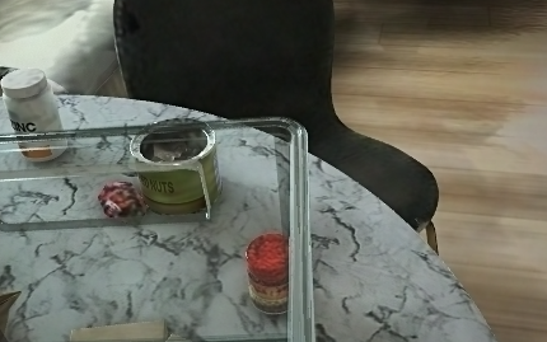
The small white bottle at pixel [36, 93] lies at roughly 28.7 inches from the camera.
The depth of the spot at [76, 122] is 32.9 inches.
A string stretched from the spot at [55, 190] to the small white bottle at pixel [36, 93] would measure 4.1 inches.
Between the spot at [241, 32] and the spot at [339, 211], the one that comes first in depth is the spot at [339, 211].
